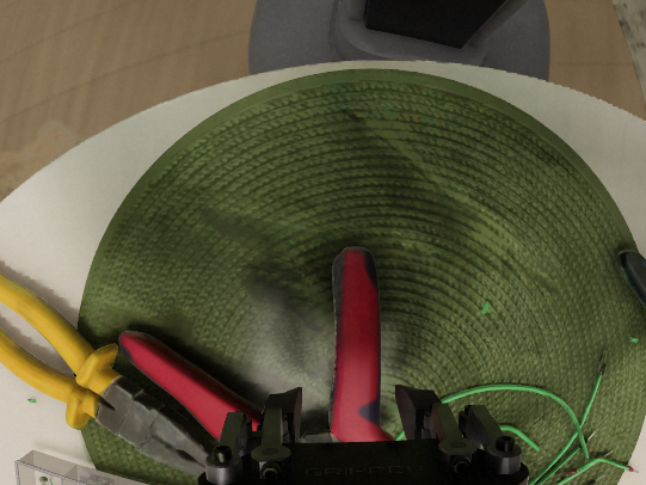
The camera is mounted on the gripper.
* **the yellow pliers at (151, 424) camera distance:** 8.8 inches
* **the surface at (82, 348) camera distance:** 9.1 inches
* **the surface at (105, 265) camera distance:** 9.8 inches
* **the surface at (367, 450) camera distance:** 5.0 inches
